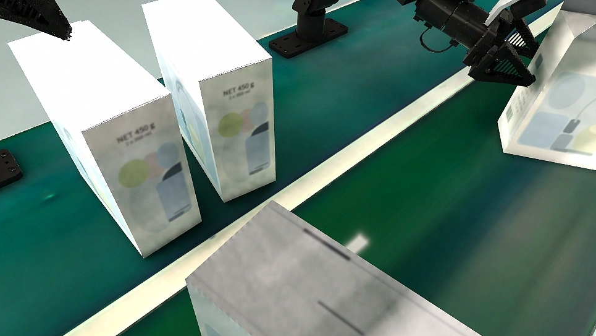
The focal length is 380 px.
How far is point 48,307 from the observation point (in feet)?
1.444

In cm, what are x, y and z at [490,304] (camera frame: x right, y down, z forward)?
(23.8, 16.9, 47.1)

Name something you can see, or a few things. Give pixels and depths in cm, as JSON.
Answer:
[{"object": "white carton", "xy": [121, 117], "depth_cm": 34.9}, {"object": "white cardboard product box", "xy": [216, 65], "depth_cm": 41.0}]

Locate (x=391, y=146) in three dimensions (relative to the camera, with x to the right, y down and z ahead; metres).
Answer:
(0.162, -0.036, 0.658)

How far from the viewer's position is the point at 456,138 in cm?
68.2

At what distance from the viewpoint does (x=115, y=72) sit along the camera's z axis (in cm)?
39.1

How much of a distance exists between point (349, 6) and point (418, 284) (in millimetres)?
789

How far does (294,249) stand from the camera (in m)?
0.266

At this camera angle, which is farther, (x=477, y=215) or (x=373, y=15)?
(x=373, y=15)

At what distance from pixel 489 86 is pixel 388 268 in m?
0.511

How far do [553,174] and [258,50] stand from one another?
529 millimetres

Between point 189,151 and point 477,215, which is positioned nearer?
point 477,215

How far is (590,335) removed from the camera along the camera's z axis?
0.447 m

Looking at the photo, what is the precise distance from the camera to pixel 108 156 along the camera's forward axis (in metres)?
0.363

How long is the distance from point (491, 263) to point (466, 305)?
0.079 m

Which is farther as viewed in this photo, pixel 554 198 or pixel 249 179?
pixel 554 198

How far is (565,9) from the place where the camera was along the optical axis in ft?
1.838

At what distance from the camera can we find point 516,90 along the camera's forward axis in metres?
0.661
